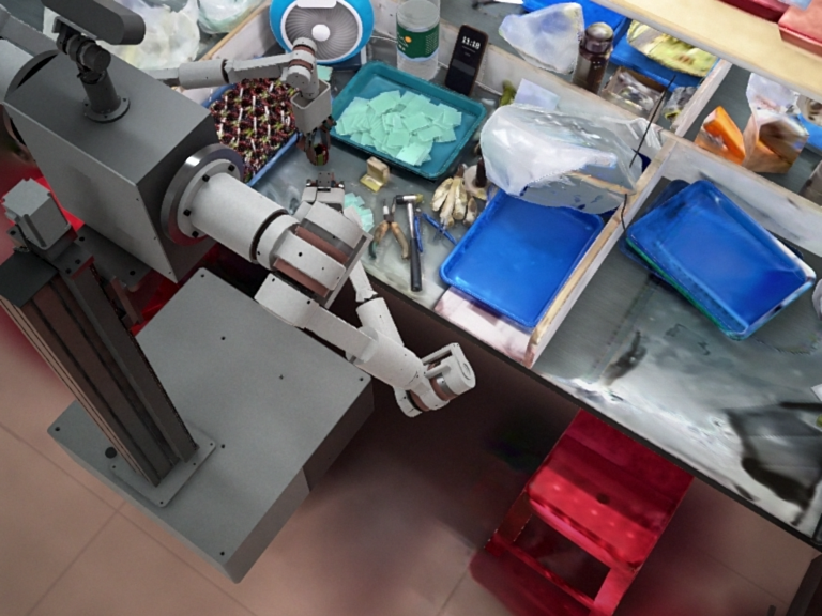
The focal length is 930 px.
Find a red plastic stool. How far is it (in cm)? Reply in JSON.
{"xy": [591, 483], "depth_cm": 205.0}
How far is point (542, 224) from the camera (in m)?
2.064
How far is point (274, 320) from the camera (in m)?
2.355
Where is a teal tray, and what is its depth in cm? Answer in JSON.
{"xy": [382, 79], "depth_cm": 226.4}
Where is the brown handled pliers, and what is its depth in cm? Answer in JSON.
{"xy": [370, 250], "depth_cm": 201.0}
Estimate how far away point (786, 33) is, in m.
1.510
